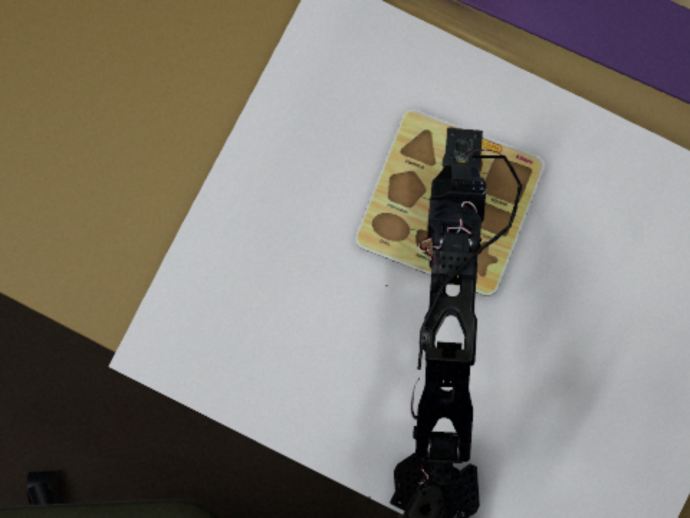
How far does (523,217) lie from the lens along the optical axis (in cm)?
242.1

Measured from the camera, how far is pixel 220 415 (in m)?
2.422

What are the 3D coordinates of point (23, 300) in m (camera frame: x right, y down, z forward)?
(-0.401, 0.051, 2.458)

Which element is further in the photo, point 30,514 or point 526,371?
point 30,514

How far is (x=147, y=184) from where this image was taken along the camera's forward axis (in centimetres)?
247.3

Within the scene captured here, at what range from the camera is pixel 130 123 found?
8.154 feet

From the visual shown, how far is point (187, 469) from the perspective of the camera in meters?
3.159

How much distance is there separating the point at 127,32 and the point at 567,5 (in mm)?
557

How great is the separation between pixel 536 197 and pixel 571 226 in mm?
55

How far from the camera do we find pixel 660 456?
2.382m

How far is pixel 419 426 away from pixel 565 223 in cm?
34.7

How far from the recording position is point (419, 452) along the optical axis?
2268 millimetres

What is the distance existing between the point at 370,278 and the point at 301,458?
236 mm

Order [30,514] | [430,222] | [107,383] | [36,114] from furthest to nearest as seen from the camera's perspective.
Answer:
[107,383], [30,514], [36,114], [430,222]

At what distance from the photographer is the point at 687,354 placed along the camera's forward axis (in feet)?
7.870

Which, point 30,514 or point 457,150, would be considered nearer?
point 457,150

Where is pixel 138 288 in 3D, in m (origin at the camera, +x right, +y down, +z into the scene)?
(-0.257, 0.037, 2.455)

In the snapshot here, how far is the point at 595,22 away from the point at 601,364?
1.413 feet

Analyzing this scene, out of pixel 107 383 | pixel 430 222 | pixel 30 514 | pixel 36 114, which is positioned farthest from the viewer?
pixel 107 383

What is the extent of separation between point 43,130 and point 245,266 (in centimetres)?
31.4

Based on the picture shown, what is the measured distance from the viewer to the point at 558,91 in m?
2.450

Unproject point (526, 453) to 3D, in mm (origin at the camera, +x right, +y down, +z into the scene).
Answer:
(220, 236, 2391)

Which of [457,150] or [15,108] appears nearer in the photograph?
[457,150]
